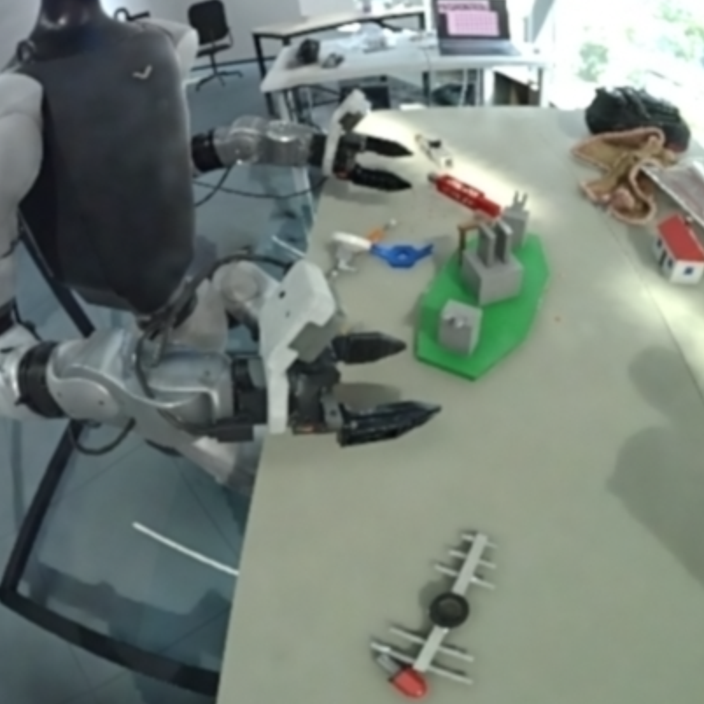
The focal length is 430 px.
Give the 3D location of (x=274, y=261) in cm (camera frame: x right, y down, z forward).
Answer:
(-5.7, -6.5, 30.3)

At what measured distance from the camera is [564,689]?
7.75 inches

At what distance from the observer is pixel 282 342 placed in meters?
0.237

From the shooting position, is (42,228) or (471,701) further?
(42,228)

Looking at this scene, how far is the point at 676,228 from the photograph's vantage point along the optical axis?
38.7 centimetres

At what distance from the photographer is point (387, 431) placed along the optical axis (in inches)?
10.83

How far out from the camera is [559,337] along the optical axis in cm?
38.2

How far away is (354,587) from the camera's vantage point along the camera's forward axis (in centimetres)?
26.9

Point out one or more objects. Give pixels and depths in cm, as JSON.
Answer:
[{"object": "brown cloth", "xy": [631, 158], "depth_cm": 52.0}, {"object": "black bag", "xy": [612, 114], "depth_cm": 58.3}]

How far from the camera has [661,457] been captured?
0.934ft

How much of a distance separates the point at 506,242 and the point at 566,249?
14.9cm

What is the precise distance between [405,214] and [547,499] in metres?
0.400

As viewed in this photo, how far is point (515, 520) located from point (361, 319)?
0.244 metres

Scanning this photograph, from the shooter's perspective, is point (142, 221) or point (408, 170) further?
point (408, 170)

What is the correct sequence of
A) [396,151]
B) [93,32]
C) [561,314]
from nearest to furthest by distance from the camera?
[93,32], [561,314], [396,151]

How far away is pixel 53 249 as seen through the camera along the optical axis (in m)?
0.330

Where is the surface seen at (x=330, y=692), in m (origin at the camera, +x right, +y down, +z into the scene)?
(-0.014, 0.227, 0.221)

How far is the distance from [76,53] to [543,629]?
54.1 cm
